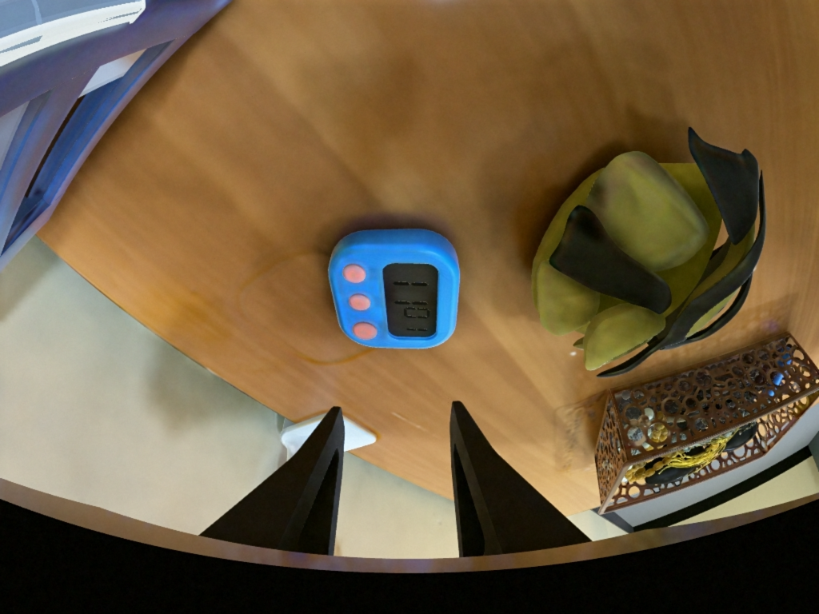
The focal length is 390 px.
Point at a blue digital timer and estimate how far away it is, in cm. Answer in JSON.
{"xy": [408, 273], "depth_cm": 17.5}
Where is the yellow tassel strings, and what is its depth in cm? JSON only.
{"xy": [704, 453], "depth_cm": 30.0}
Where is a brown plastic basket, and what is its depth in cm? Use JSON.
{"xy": [616, 396], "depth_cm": 27.8}
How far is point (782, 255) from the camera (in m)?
0.177
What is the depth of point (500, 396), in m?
0.275
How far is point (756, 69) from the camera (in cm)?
10.3
